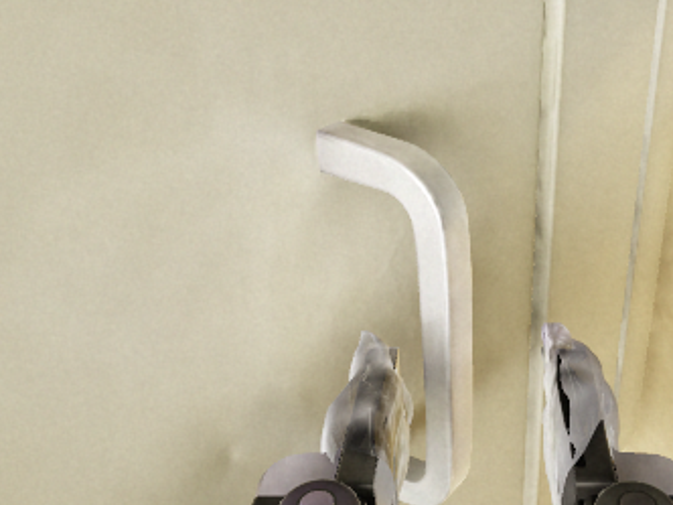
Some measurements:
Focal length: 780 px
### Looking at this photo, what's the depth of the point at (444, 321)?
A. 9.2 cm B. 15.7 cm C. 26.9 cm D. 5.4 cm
B

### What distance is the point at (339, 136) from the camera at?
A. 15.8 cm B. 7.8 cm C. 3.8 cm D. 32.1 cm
A

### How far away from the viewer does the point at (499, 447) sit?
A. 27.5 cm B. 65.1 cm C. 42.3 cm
A

